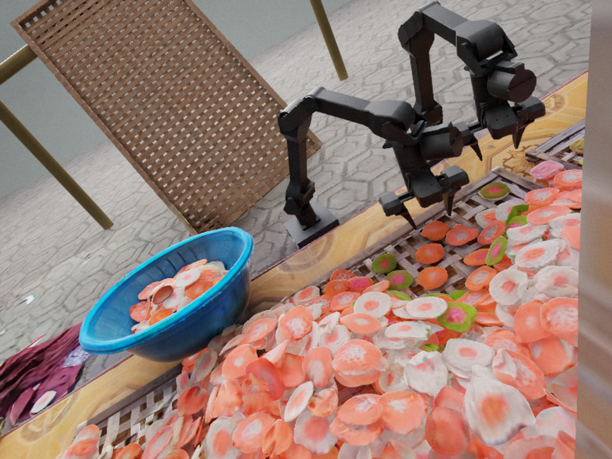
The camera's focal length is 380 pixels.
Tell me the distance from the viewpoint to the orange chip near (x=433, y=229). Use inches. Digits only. 34.6
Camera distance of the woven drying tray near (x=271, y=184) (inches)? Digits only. 57.7
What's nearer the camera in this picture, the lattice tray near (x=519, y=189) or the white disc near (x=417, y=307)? white disc
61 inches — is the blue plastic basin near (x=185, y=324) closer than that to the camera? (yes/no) Yes
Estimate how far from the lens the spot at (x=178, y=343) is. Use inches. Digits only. 31.9
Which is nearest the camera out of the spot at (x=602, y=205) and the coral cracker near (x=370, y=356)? spot at (x=602, y=205)
